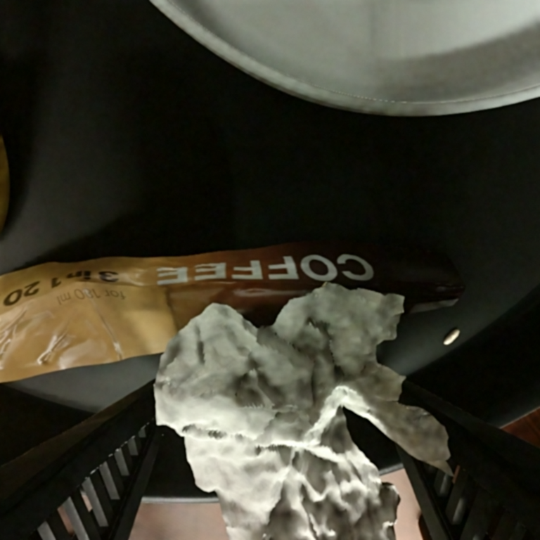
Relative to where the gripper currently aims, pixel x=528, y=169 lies 8.3 cm right and 8.2 cm up.
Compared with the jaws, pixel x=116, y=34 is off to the left.
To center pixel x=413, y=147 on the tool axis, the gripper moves 4.4 cm right and 8.9 cm up.
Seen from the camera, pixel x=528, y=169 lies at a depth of 7.3 cm.
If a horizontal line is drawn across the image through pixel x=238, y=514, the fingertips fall above it.
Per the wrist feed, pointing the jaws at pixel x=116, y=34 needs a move up.
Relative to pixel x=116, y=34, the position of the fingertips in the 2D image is lower.
